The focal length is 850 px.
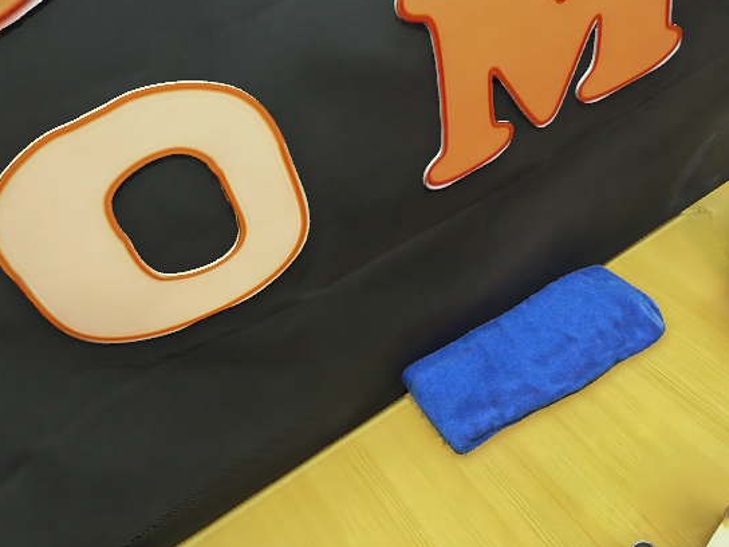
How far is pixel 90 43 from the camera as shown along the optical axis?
69.8 centimetres

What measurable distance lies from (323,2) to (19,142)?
291mm

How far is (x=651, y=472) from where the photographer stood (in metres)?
1.090

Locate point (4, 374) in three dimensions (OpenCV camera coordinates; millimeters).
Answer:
(-385, 108, 913)

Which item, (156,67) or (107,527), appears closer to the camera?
(156,67)

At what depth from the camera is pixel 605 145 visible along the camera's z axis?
113.6cm

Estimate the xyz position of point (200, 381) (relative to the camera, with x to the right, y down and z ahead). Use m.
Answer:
(-0.204, 0.134, 1.057)

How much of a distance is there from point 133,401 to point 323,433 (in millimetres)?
344

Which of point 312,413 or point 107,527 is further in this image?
point 312,413

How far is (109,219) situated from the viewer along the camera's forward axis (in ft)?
2.649

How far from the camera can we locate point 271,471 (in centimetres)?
125.4

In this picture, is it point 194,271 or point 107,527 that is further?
point 107,527

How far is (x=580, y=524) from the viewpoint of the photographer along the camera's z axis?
106.9 centimetres

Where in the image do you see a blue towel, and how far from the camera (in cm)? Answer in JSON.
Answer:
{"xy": [542, 363], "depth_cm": 122.6}

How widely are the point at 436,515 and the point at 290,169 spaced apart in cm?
54.6

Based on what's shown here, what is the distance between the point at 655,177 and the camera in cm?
133.1

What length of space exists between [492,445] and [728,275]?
455mm

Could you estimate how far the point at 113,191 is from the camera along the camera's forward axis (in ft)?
2.584
